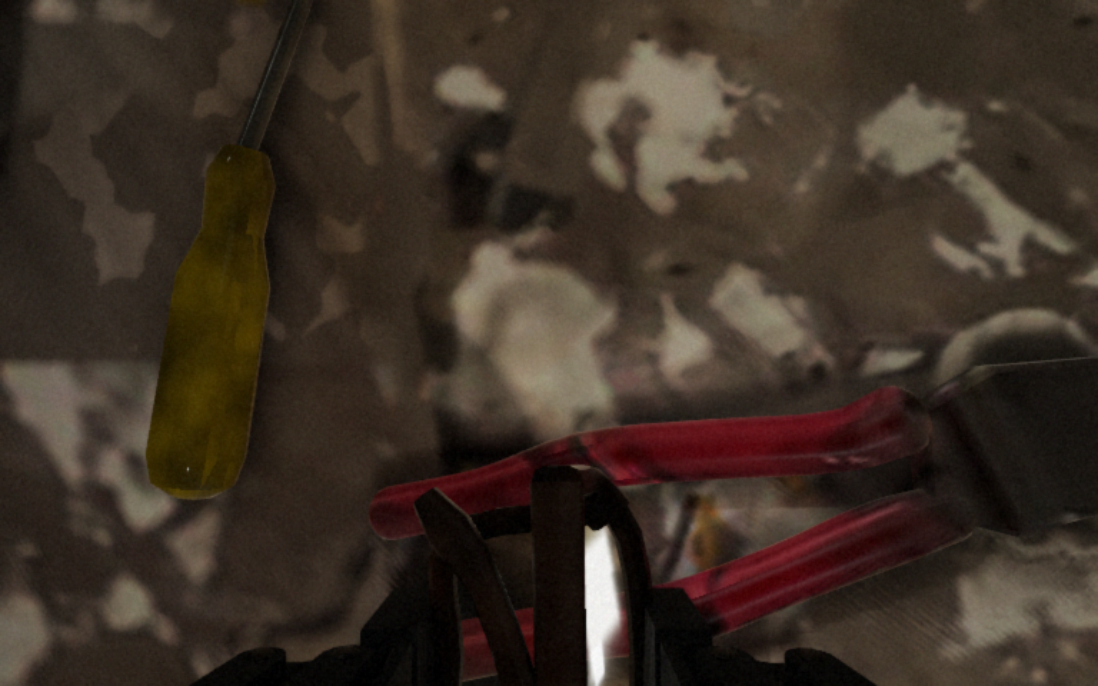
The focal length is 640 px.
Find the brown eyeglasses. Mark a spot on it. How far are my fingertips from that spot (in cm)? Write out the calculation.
Where the fingertips would meet: pixel (539, 646), depth ≈ 10.5 cm
Brown eyeglasses: pixel (546, 615), depth ≈ 8.1 cm
Ahead = object depth - fingertip depth = 8.1 - 10.5 = -2.4 cm
Right of the fingertips ≈ 0.1 cm
Down from the fingertips ≈ -1.5 cm
Total distance = sqrt(ahead^2 + right^2 + down^2) = sqrt((-2.4)^2 + 0.1^2 + (-1.5)^2) = 2.8 cm
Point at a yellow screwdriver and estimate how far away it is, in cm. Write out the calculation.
Location: (199, 428)
Edges: (188, 498), (256, 90)
Span in the image = sqrt((256 - 188)^2 + (498 - 90)^2) = 414 px
Actual span ≈ 11.4 cm
Depth = focal length * actual span / span in the image = 640 * 11.4 / 414 = 17.6 cm
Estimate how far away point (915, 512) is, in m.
0.14
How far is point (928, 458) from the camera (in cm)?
14.6
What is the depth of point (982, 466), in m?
0.14
